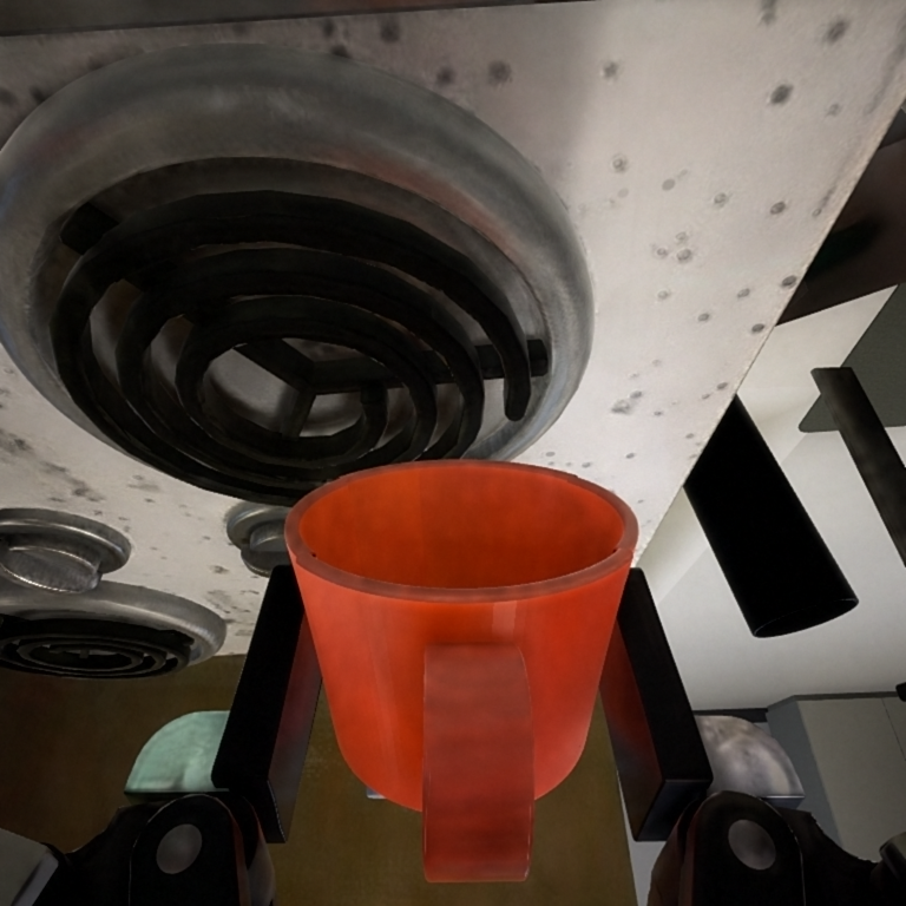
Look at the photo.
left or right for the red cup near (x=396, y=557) left
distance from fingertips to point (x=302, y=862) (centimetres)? 30.3
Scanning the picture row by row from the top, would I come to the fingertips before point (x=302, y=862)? yes
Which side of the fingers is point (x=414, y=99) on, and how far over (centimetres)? 0.7 left
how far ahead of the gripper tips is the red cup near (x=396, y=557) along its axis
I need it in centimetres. 1.1
